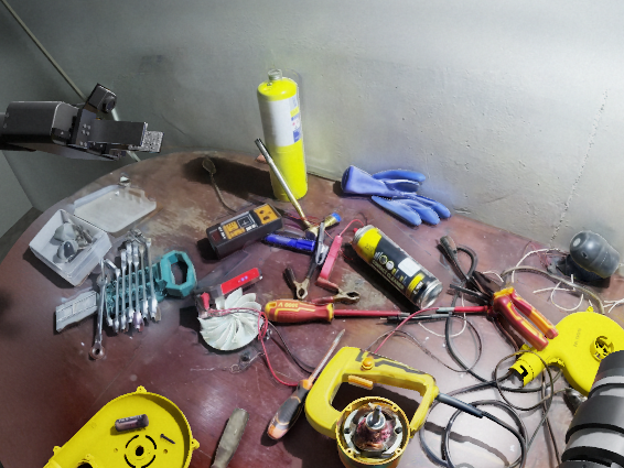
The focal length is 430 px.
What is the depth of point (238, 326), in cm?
63.4
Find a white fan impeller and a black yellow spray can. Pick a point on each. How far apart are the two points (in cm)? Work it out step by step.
White fan impeller: at (226, 337), depth ≈ 62.7 cm
Black yellow spray can: at (418, 290), depth ≈ 62.0 cm
Difference in the image plane ≈ 29.4 cm
Depth difference = 62.7 - 62.0 = 0.7 cm
Distance = sqrt(difference in the image plane^2 + depth difference^2) = sqrt(29.4^2 + 0.7^2) = 29.4 cm
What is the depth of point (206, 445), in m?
0.541
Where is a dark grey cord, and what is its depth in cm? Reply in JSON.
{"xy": [523, 444], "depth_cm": 46.2}
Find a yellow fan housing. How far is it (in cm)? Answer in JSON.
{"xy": [101, 433], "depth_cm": 53.0}
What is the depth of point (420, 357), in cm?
60.1
